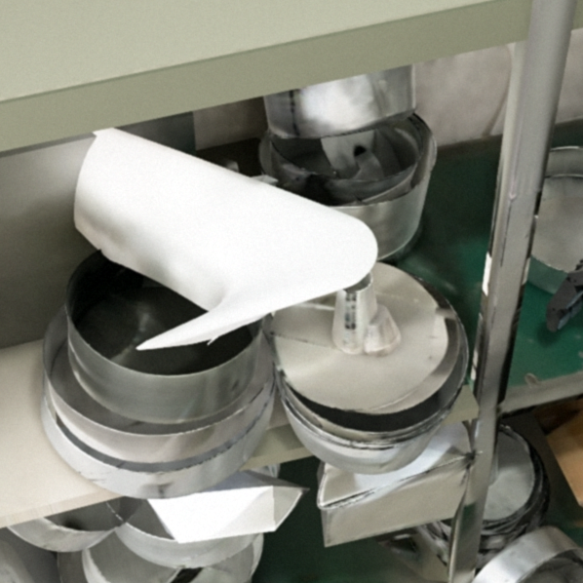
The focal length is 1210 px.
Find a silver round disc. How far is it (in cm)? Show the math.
Location: (369, 344)
Edge pixels: (290, 384), (450, 306)
Size in pixels = √((450 - 290)² + (384 - 306)²) = 178 px
Physical size ≈ 20.6 cm
Depth = focal length · physical size / size in pixels = 1210 · 20.6 / 178 = 140.0 cm
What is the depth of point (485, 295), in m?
1.36
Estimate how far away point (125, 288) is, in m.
1.46
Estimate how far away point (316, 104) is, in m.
1.40
